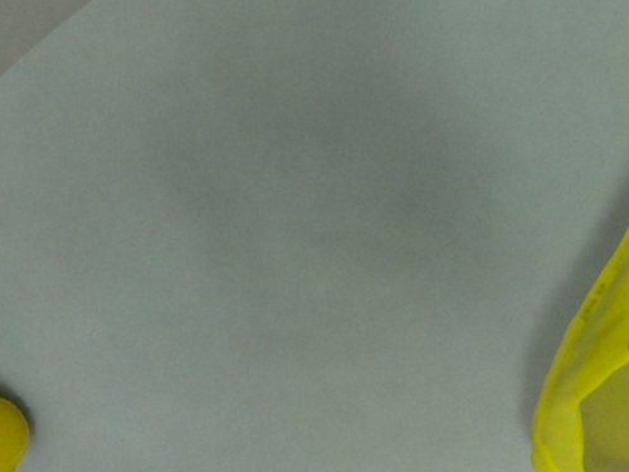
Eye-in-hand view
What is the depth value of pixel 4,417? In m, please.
0.314

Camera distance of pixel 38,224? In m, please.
0.274

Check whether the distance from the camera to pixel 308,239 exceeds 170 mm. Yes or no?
Yes.

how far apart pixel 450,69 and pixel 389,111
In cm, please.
3.3

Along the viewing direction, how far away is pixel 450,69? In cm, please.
20.9

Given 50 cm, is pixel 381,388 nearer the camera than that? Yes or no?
Yes.

